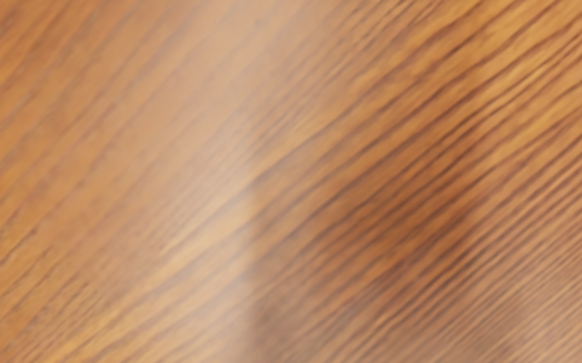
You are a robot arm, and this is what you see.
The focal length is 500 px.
> What distance is pixel 36,37 from the camera at, in millimeters?
The camera is 212 mm from pixel 36,37.
> What distance is pixel 46,84 from the camera at, in millimeters?
The camera is 214 mm from pixel 46,84.
> What distance is pixel 575,85 from the camera at, in millimeters?
The camera is 202 mm from pixel 575,85.
> What distance is pixel 289,247 from the camera at, in millimeters?
The camera is 215 mm from pixel 289,247.
> What distance is pixel 355,79 from the camera at, in millimeters?
The camera is 207 mm from pixel 355,79.
> What distance is pixel 558,140 from the camera at, in millimeters?
The camera is 204 mm from pixel 558,140.
> how far away is pixel 371,310 from the camera in this shot
Answer in millimeters.
Looks like 216 mm.
